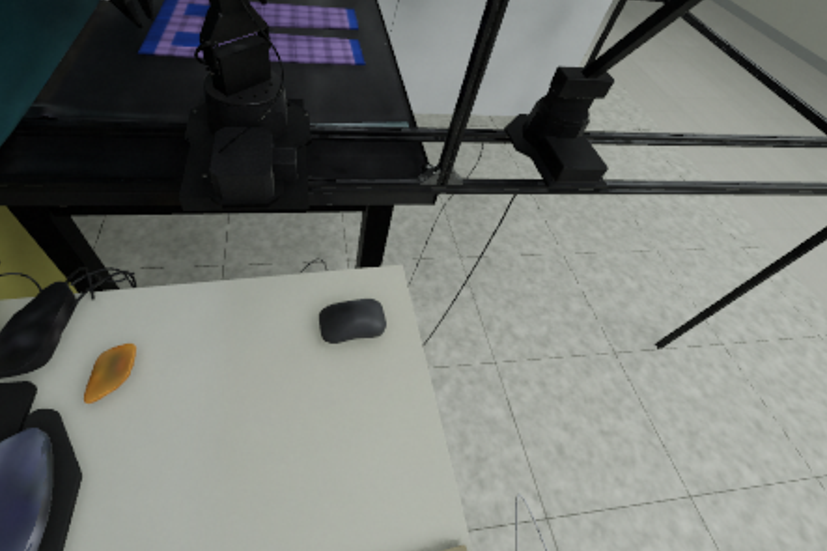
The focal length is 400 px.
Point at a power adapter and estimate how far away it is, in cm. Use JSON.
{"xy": [47, 320], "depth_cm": 47.8}
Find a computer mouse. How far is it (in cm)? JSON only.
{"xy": [366, 314], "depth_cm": 52.6}
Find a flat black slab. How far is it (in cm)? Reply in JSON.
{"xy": [42, 421], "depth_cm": 43.3}
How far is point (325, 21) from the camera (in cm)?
105.7
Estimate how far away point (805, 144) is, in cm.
94.9
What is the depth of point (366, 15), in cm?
111.9
